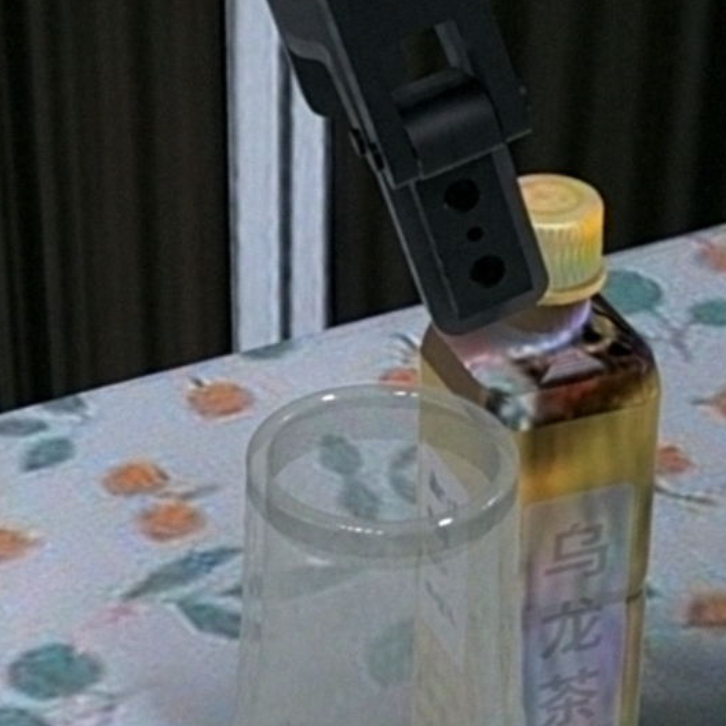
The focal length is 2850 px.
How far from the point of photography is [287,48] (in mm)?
572

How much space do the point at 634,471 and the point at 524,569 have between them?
41 mm

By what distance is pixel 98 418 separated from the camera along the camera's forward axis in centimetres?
104.3

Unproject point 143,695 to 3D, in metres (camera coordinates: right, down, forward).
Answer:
(-0.070, 0.106, 0.904)

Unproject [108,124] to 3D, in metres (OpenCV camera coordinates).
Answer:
(-0.135, -0.126, 1.512)

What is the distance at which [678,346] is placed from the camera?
3.578ft

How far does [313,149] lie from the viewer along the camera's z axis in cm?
162.0

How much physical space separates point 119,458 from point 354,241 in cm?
65.4

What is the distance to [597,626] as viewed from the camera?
81.7cm

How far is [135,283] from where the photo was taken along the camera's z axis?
1.579m

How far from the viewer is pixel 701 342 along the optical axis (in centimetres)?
109.3

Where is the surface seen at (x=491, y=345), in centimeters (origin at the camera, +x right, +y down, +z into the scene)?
(3.5, -0.5, 78.1)

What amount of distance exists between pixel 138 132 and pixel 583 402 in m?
0.794

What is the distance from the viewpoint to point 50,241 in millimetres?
1503

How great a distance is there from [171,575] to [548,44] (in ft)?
2.290

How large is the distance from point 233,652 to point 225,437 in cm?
12.9

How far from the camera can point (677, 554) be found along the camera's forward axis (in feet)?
3.193
